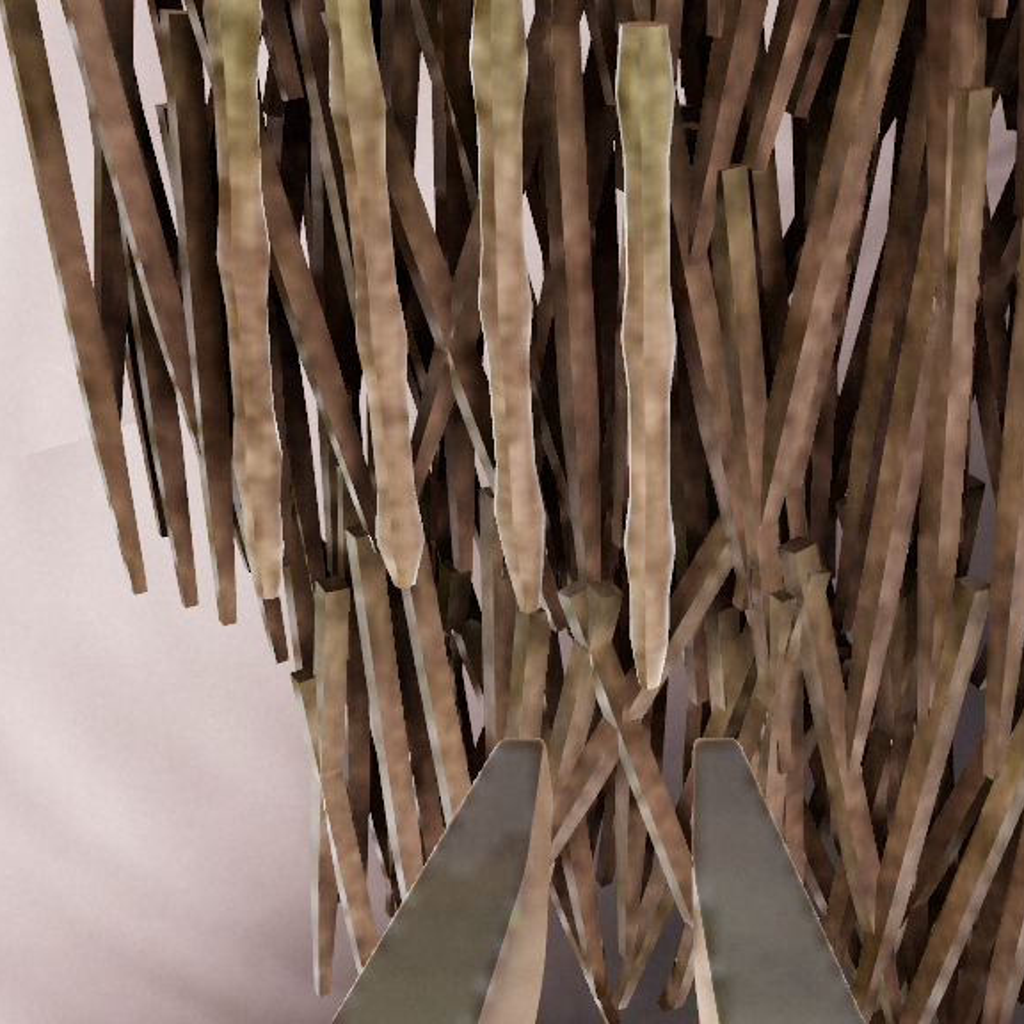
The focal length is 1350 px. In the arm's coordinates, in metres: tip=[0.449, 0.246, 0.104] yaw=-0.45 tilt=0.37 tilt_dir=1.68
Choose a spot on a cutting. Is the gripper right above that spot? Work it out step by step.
Cutting: at (648, 271)
Spot straight below the gripper: (731, 509)
Error right in the image ≈ -0.009 m
Error up in the image ≈ 0.033 m
Image right, in the arm's axes = (cos(yaw), sin(yaw)) = (cos(-0.45), sin(-0.45)) = (0.900, -0.435)
Image up, in the arm's axes = (-sin(yaw), cos(yaw)) = (0.435, 0.900)
Move = error right × image right + error up × image up = -0.009 × (0.900, -0.435) + 0.033 × (0.435, 0.900) = (0.006, 0.034) m
Goal = tip + move = (0.449, 0.246) + (0.006, 0.034) = (0.455, 0.280) m
Distance to move = √(0.006² + 0.034²) = 0.035 m
Lined up (within 0.02 m)? 0.035 ≥ 0.02, so no
